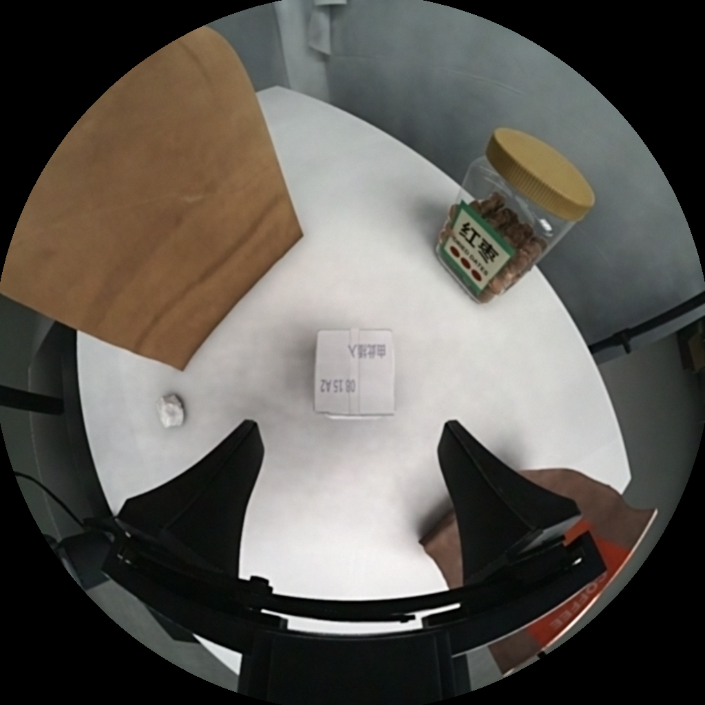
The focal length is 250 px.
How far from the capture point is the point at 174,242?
0.453 ft

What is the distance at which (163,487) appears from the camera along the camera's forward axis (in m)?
0.055

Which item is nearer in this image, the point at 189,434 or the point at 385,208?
the point at 189,434

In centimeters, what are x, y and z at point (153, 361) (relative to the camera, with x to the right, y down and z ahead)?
(-24.8, 1.1, 23.8)

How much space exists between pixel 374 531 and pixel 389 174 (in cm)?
44.6

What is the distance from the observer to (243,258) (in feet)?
0.706

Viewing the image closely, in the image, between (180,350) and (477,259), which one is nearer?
(477,259)

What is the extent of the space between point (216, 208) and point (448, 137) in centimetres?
67.7

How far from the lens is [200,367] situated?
23.4 cm

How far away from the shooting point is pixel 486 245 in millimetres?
175

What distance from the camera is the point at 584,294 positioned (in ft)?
1.262

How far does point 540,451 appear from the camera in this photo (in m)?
0.199

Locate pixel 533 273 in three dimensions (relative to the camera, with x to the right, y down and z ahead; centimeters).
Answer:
(23.5, -10.3, 25.2)

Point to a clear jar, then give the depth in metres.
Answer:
(529, 202), 0.117 metres

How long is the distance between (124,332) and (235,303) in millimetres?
126

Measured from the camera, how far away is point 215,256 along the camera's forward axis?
183mm

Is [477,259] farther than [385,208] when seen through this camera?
No

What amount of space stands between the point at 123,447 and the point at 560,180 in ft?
1.697
